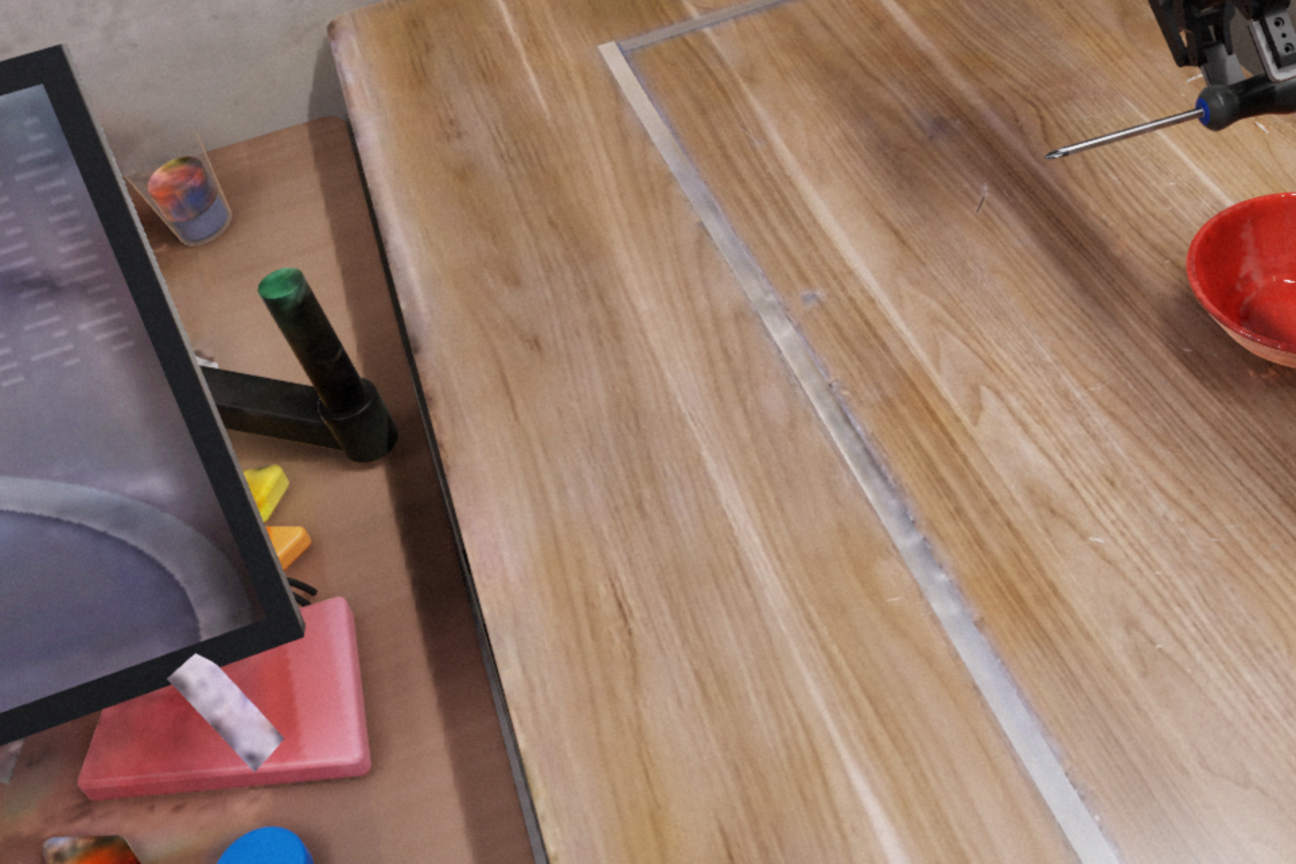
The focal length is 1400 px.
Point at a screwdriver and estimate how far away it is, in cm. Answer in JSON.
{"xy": [1225, 100], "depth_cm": 83.7}
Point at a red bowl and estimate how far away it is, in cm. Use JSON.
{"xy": [1250, 257], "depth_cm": 100.9}
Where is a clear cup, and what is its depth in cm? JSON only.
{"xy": [205, 209], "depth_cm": 139.5}
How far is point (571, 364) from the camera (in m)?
1.053
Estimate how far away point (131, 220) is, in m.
0.788
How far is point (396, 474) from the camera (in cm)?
116.0
